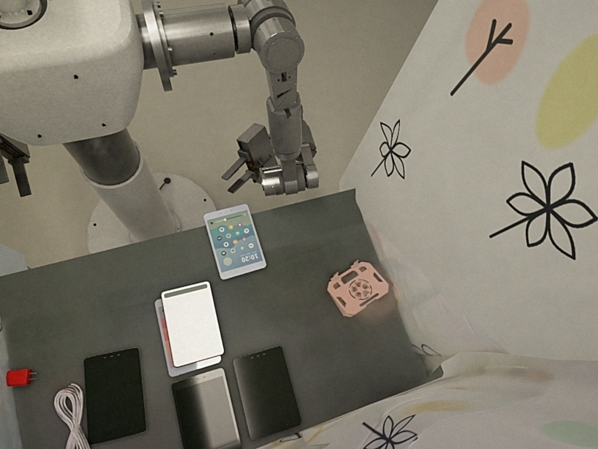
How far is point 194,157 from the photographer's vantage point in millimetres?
2048

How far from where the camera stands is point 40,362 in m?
1.00

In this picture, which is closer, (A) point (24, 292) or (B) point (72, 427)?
(B) point (72, 427)

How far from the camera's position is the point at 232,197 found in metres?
2.01

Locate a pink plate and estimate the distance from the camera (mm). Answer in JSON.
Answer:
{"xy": [339, 292], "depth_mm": 1129}

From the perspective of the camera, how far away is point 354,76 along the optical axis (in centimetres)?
234.9

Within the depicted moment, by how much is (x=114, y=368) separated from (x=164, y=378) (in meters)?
0.13

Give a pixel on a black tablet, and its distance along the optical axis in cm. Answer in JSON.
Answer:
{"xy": [200, 414], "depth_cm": 101.3}

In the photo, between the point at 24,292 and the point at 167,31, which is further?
the point at 24,292

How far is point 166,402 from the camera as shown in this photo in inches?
40.03

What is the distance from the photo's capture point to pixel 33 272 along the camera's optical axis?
1069mm

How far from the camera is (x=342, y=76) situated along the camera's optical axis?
2.34m

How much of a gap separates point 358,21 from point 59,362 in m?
2.37

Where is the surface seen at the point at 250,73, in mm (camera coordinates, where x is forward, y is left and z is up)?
(2253, 271, 836)

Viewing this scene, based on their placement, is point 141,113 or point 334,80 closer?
point 141,113

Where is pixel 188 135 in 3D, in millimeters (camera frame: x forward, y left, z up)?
(2083, 565, 457)

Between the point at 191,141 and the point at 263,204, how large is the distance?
1.623ft

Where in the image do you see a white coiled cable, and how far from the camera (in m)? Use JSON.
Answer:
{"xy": [75, 414], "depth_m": 0.975}

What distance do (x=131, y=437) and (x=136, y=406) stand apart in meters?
0.07

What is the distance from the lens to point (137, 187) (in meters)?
1.09
